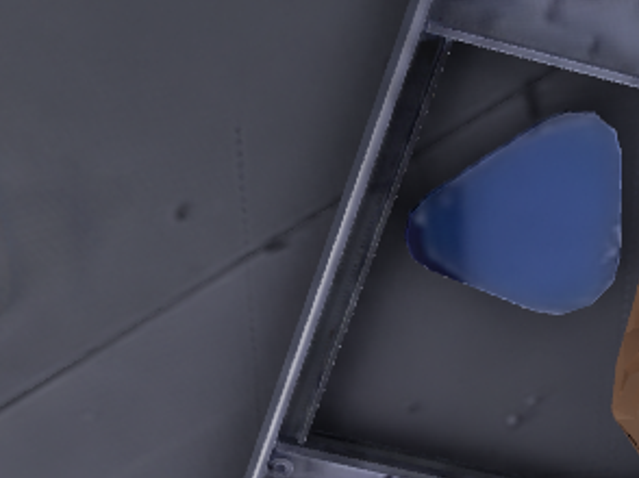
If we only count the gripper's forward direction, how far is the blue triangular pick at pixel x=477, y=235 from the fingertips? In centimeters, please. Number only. 4.9
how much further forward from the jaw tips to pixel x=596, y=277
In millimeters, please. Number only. 49
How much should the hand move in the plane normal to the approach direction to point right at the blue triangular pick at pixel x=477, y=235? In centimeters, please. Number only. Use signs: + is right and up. (4.3, -1.9)
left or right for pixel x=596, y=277 right
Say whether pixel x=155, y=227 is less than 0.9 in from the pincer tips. No.
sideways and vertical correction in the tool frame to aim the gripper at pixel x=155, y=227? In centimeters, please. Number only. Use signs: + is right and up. (-0.1, -1.9)
